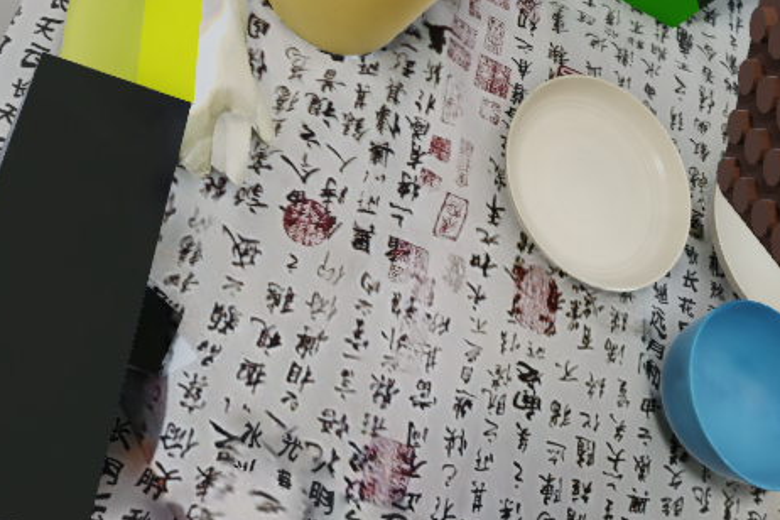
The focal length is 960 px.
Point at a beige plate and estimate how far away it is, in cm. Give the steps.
Pixel: (559, 166)
Edges: (545, 81), (648, 286)
Span in pixels = sqrt((648 - 545)**2 + (286 - 81)**2) = 229 px
Real span ~ 19.6 cm
Distance from the camera = focal length * real span / span in pixels = 960 * 19.6 / 229 = 82.2 cm
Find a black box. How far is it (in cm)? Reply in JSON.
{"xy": [78, 250], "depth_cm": 44.6}
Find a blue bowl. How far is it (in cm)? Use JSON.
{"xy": [740, 379], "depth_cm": 84.2}
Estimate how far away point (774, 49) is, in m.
0.079
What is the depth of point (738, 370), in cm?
84.3
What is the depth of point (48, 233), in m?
0.443
